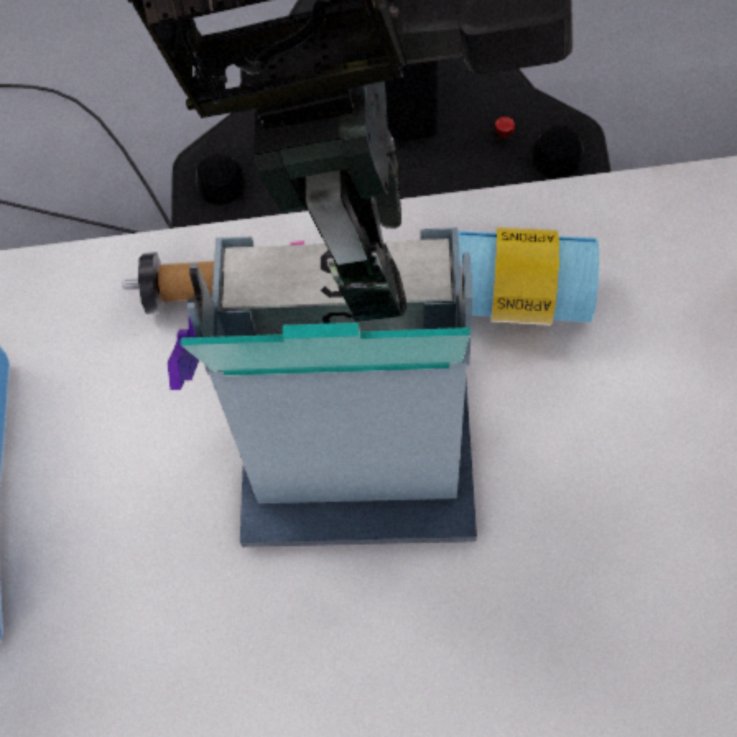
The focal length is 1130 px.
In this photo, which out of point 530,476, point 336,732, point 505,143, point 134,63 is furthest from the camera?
point 134,63

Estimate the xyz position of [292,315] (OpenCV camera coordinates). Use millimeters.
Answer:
(-47, -33, 690)

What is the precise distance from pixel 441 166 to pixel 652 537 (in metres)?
0.842

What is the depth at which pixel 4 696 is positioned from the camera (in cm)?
82.1

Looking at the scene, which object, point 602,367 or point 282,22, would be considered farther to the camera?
point 602,367

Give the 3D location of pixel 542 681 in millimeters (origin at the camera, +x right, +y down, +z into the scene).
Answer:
(121, 219, 812)

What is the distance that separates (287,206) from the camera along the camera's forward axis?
21.85 inches

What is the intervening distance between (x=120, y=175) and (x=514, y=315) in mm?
1251

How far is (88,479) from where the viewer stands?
35.14 inches

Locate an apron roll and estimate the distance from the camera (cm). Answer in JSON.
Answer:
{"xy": [571, 305], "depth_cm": 88.5}

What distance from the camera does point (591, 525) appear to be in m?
0.860

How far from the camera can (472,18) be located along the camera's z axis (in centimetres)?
47.6

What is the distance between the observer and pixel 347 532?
850mm

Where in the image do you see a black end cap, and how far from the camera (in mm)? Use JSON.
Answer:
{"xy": [148, 300], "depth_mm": 921}

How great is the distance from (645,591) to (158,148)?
1410 mm

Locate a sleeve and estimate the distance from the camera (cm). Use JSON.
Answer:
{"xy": [532, 262], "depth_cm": 87.6}

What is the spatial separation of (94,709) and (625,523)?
16.16 inches

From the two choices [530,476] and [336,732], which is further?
[530,476]

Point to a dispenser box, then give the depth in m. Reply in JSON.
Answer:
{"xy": [324, 395], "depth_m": 0.690}

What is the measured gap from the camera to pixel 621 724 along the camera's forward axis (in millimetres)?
797

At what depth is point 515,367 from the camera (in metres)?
0.920
